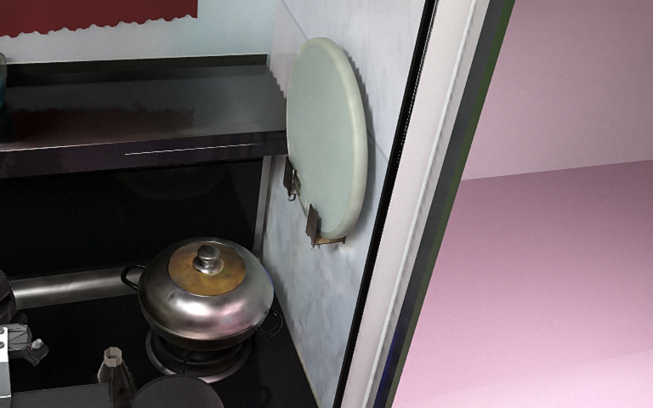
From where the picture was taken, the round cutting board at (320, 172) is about 1.30 meters away.
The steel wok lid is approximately 0.27 meters in width.
